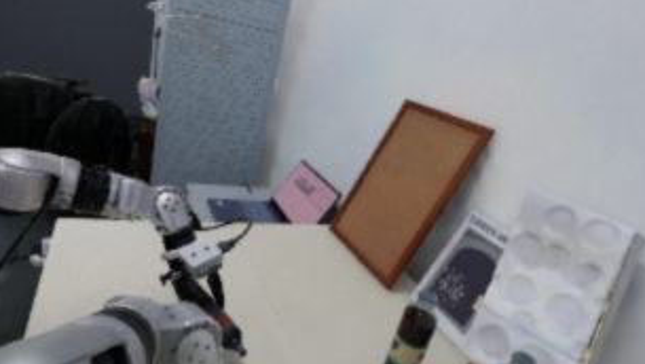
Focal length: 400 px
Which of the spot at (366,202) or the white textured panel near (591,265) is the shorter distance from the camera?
white textured panel near (591,265)
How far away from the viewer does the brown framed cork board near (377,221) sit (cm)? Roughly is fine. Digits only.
104
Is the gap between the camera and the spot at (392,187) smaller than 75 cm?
no
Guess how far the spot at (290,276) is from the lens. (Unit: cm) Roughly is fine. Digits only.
89
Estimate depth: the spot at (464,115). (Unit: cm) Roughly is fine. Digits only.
97
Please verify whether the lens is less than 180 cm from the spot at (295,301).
yes
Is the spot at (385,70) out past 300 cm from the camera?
no
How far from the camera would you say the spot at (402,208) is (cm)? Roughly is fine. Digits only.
99
